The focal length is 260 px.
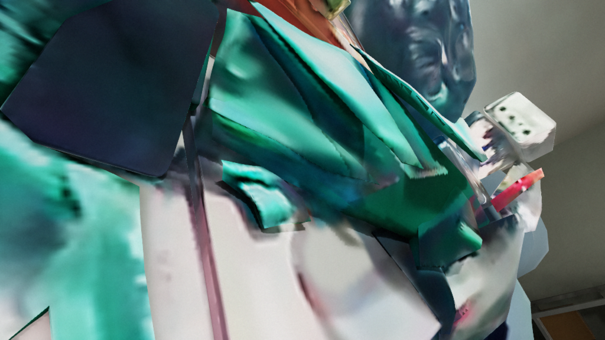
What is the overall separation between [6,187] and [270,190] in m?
0.130

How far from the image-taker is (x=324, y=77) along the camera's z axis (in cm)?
20.4

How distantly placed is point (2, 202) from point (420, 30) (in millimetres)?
481

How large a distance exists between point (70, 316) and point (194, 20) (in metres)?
0.203

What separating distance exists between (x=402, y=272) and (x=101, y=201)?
0.312 meters

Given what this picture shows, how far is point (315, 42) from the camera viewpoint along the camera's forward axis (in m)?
0.236

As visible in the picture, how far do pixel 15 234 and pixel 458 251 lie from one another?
16.59 inches

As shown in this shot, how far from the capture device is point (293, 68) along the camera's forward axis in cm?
22.4

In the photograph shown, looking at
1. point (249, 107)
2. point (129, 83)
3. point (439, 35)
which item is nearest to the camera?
point (129, 83)

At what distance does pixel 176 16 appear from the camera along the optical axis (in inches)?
7.66

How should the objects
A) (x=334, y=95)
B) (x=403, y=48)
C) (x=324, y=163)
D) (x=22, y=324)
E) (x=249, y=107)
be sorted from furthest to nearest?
(x=403, y=48) > (x=334, y=95) > (x=324, y=163) > (x=249, y=107) > (x=22, y=324)

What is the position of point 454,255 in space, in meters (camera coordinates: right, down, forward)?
(0.206, 0.116, 0.358)

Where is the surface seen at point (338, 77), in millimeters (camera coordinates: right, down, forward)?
(29, -73, 210)

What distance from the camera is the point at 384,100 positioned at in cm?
25.9

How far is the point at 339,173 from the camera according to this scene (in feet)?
0.728

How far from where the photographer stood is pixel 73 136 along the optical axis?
0.131m

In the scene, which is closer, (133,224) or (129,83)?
(133,224)

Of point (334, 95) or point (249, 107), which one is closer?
point (249, 107)

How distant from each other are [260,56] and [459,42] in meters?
0.401

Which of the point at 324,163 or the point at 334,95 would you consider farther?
the point at 334,95

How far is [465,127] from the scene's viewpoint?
355 mm

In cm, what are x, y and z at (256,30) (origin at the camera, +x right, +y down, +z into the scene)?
(-3.8, -11.4, 21.6)

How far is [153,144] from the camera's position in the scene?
0.160m
